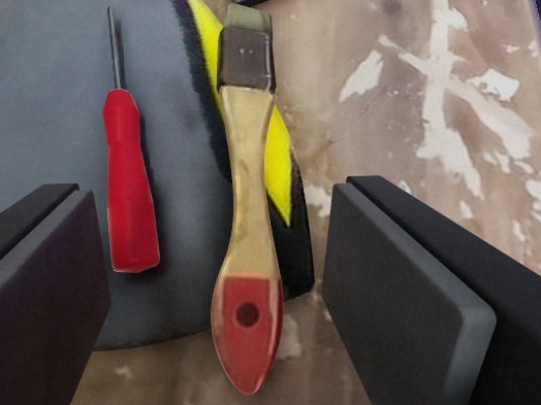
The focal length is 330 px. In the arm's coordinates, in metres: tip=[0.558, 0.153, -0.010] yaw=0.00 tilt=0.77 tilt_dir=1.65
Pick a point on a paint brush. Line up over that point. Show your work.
Paint brush: pixel (251, 268)
Where the gripper would land: (227, 278)
Offset right in the image ≈ 0.008 m
Offset up in the image ≈ 0.004 m
Image right, in the arm's axes = (cos(yaw), sin(yaw)) = (cos(0.00), sin(0.00)) = (1.000, 0.000)
Image up, in the arm's axes = (-sin(yaw), cos(yaw)) = (0.000, 1.000)
Move = offset right × image right + offset up × image up = 0.008 × (1.000, 0.000) + 0.004 × (0.000, 1.000) = (0.008, 0.004) m
New position = tip + move = (0.558, 0.153) + (0.008, 0.004) = (0.566, 0.157) m
Distance to move = √(0.008² + 0.004²) = 0.009 m
Already lined up (within 0.02 m)? 0.009 < 0.02, so yes
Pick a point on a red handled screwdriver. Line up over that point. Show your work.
Red handled screwdriver: pixel (124, 198)
Where the gripper would land: (227, 278)
Offset right in the image ≈ -0.035 m
Offset up in the image ≈ 0.029 m
Image right, in the arm's axes = (cos(yaw), sin(yaw)) = (cos(0.00), sin(0.00)) = (1.000, 0.000)
Image up, in the arm's axes = (-sin(yaw), cos(yaw)) = (0.000, 1.000)
Move = offset right × image right + offset up × image up = -0.035 × (1.000, 0.000) + 0.029 × (0.000, 1.000) = (-0.035, 0.029) m
New position = tip + move = (0.558, 0.153) + (-0.035, 0.029) = (0.523, 0.182) m
Distance to move = √((-0.035)² + 0.029²) = 0.045 m
Already lined up (within 0.02 m)? 0.045 ≥ 0.02, so no
